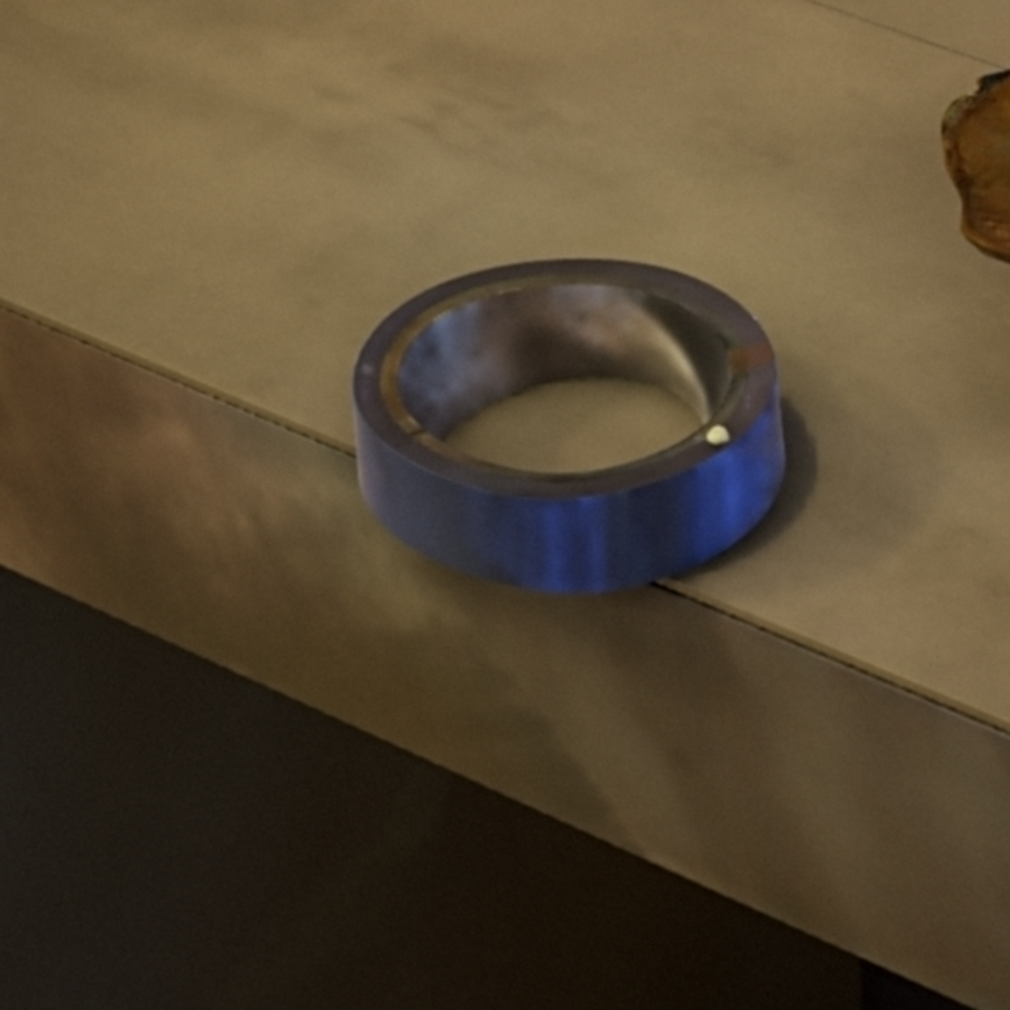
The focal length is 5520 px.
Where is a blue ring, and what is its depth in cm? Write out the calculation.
Location: (446, 381)
Edges: (355, 444), (778, 408)
Size in pixels = √((778 - 355)² + (444 - 408)²) = 425 px
Real size ≈ 9.4 cm
Depth = focal length × real size / size in pixels = 5520 × 9.4 / 425 = 122.1 cm
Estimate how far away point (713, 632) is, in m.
1.21
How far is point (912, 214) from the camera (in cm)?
133.5
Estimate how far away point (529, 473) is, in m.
1.20
